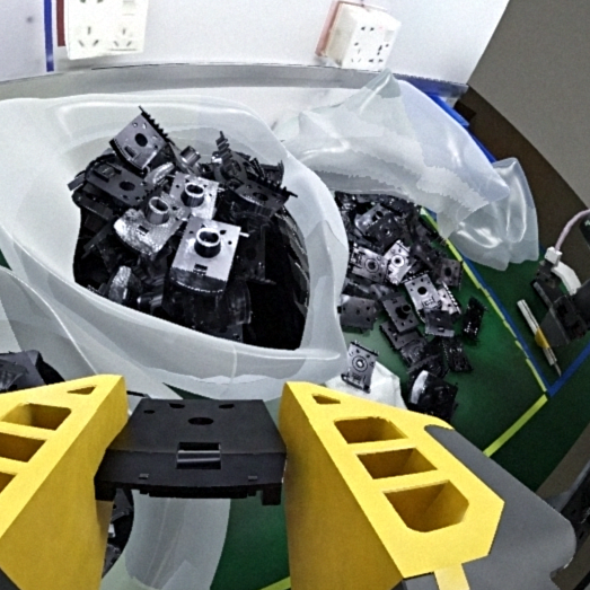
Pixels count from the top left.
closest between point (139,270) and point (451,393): point (139,270)
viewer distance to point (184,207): 12 inches
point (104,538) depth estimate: 3 inches
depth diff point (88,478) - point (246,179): -11 inches
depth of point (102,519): 3 inches
